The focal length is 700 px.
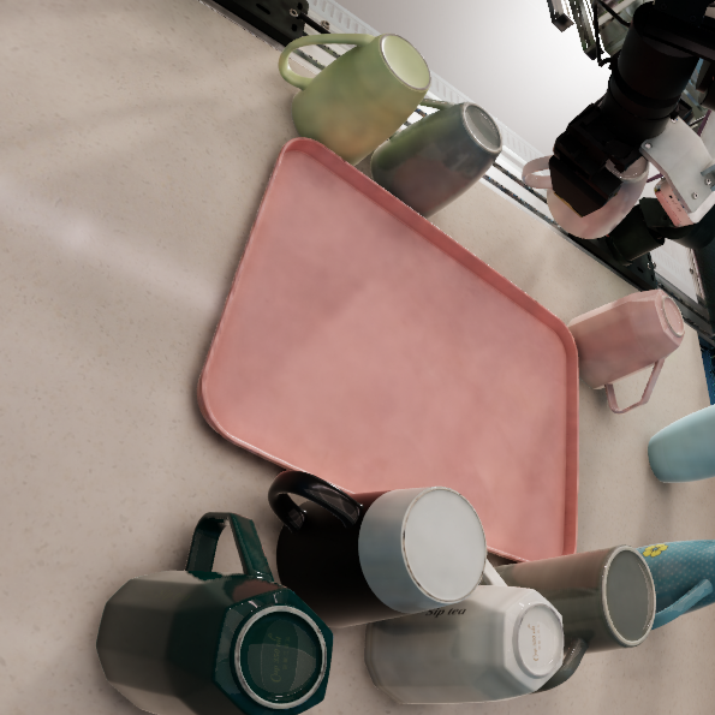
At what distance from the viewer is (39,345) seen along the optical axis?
14.42 inches

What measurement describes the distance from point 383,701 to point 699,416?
1.583 ft

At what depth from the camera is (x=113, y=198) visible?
425 mm

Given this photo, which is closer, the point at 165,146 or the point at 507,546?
the point at 165,146

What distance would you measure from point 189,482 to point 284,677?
6.00 inches

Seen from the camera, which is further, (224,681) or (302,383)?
(302,383)

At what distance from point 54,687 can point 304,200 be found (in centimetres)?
38.9

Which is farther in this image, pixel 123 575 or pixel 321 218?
pixel 321 218

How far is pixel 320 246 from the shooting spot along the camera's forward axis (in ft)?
1.74

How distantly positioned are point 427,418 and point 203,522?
223 mm

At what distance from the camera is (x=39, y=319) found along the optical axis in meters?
0.37

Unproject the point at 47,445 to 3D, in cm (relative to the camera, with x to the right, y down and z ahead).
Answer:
(-16.7, 5.4, 35.4)

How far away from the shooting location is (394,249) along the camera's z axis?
1.923 ft

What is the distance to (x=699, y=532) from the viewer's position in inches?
31.30

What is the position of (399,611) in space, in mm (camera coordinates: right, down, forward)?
(23, 145, 380)

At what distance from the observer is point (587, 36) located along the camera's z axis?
1.12 metres

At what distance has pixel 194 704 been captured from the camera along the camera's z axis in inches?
10.82
